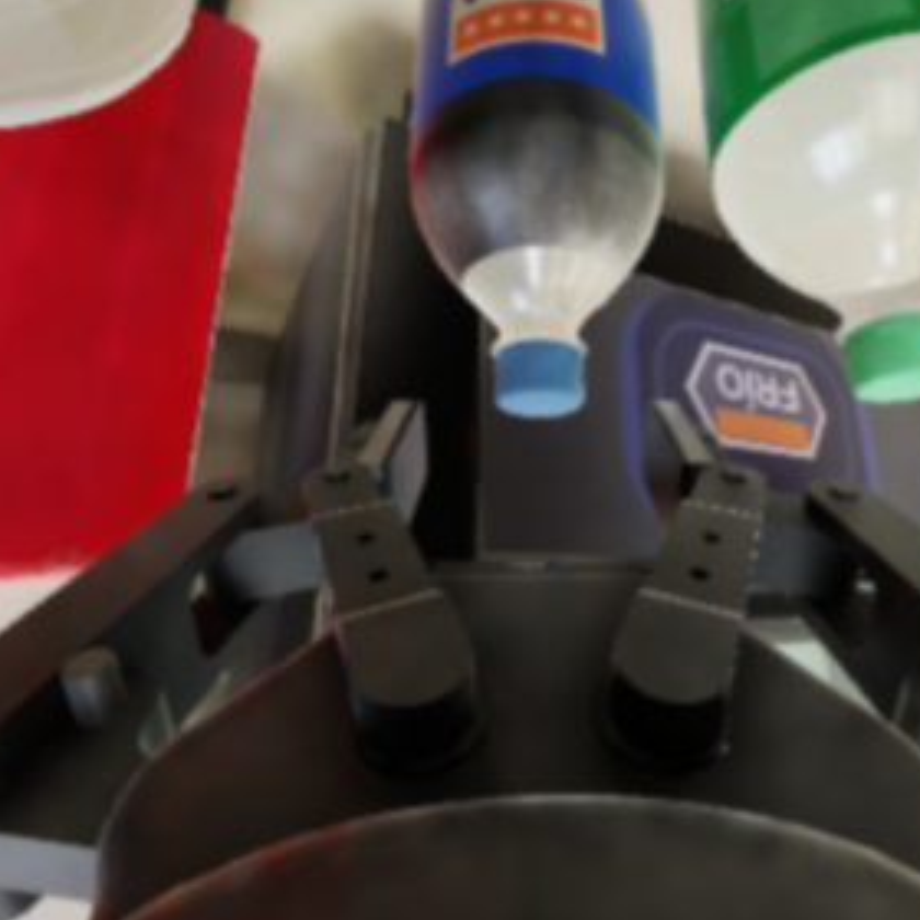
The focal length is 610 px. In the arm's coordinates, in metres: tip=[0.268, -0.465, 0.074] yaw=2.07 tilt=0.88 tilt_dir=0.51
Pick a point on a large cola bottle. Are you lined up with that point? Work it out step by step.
Large cola bottle: at (510, 34)
Going straight down, the gripper lands at: (533, 158)
Offset right in the image ≈ -0.007 m
Offset up in the image ≈ 0.006 m
Image right, in the arm's axes = (cos(yaw), sin(yaw)) = (cos(2.07), sin(2.07)) = (-0.479, 0.878)
Image up, in the arm's axes = (-sin(yaw), cos(yaw)) = (-0.878, -0.479)
Move = offset right × image right + offset up × image up = -0.007 × (-0.479, 0.878) + 0.006 × (-0.878, -0.479) = (-0.002, -0.009) m
New position = tip + move = (0.268, -0.465) + (-0.002, -0.009) = (0.266, -0.474) m
Length of the move = √((-0.002)² + (-0.009)²) = 0.009 m
Lined up (within 0.02 m)? 0.009 < 0.02, so yes
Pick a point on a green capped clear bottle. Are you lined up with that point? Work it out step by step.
Green capped clear bottle: at (875, 50)
Going straight down, the gripper lands at: (533, 158)
Offset right in the image ≈ 0.090 m
Offset up in the image ≈ 0.031 m
Image right, in the arm's axes = (cos(yaw), sin(yaw)) = (cos(2.07), sin(2.07)) = (-0.479, 0.878)
Image up, in the arm's axes = (-sin(yaw), cos(yaw)) = (-0.878, -0.479)
Move = offset right × image right + offset up × image up = 0.090 × (-0.479, 0.878) + 0.031 × (-0.878, -0.479) = (-0.070, 0.064) m
New position = tip + move = (0.268, -0.465) + (-0.070, 0.064) = (0.198, -0.401) m
Length of the move = √((-0.070)² + 0.064²) = 0.095 m
Lined up (within 0.02 m)? 0.095 ≥ 0.02, so no
